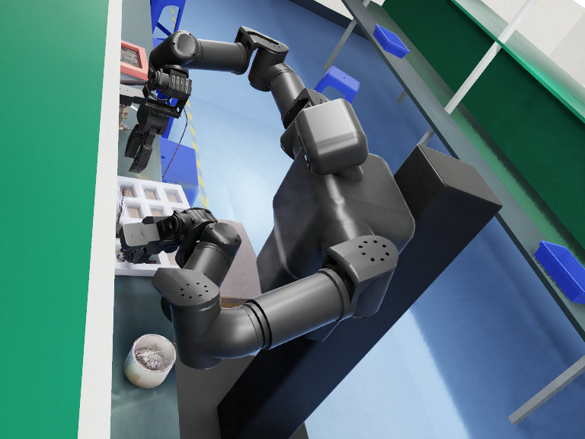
straight-line distance the white cup seen at (132, 368) to point (107, 113) = 53.9 centimetres
straight-line distance point (90, 74) to point (411, 426) = 224.0 centimetres
straight-line distance point (220, 276) to point (180, 89) = 55.3 centimetres
straight-line distance point (72, 297) to point (139, 110) = 99.1 centimetres
point (72, 297) z-depth = 53.6 centimetres
range to the white cup seen at (132, 368) = 113.2 centimetres
point (139, 110) vs point (411, 426) farther = point (411, 426)
point (90, 74) distance to camera = 85.5 centimetres
